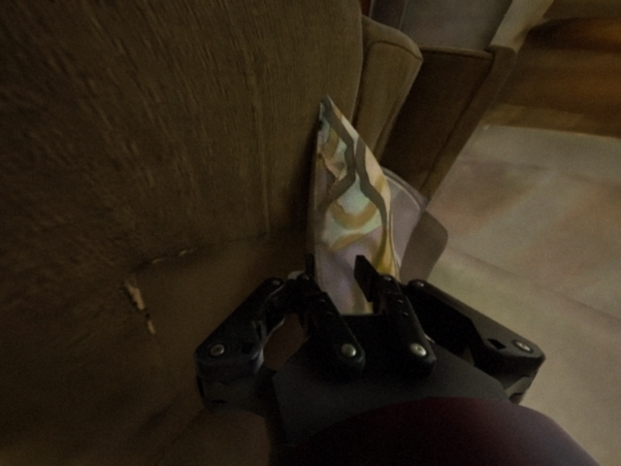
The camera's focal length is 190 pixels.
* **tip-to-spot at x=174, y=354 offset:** 7.2 inches left, 5.1 inches down, 1.0 inches forward
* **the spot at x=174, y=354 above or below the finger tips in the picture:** below
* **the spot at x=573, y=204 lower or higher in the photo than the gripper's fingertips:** higher
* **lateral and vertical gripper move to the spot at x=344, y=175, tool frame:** 1.2 inches right, 2.9 inches up
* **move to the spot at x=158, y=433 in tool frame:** 10.4 inches left, 12.7 inches down, 2.0 inches forward
